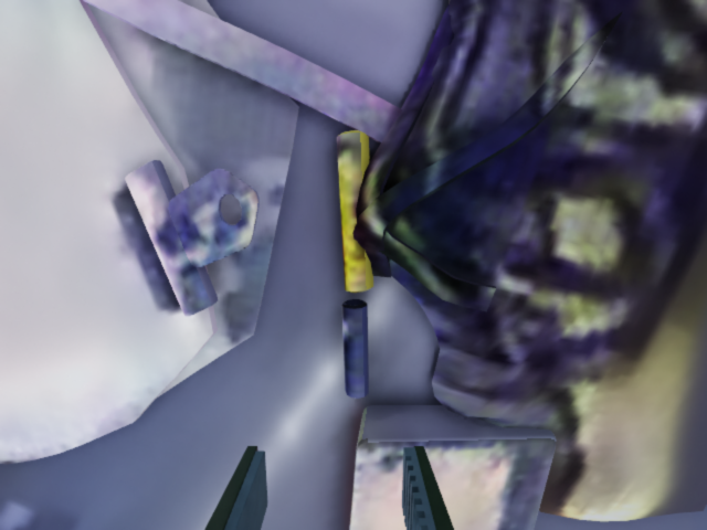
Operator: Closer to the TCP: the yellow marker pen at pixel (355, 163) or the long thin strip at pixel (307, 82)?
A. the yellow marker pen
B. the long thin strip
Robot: A. the yellow marker pen
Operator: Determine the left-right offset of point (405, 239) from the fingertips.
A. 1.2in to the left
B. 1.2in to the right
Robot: B. 1.2in to the right
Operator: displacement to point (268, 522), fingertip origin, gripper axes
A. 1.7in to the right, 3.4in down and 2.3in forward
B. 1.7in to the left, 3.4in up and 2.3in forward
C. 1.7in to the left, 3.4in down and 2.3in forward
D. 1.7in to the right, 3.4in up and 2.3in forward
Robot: C. 1.7in to the left, 3.4in down and 2.3in forward
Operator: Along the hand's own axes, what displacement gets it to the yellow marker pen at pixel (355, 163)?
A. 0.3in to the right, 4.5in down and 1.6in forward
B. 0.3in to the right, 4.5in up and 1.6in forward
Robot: B. 0.3in to the right, 4.5in up and 1.6in forward
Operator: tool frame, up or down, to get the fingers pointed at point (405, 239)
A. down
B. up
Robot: B. up
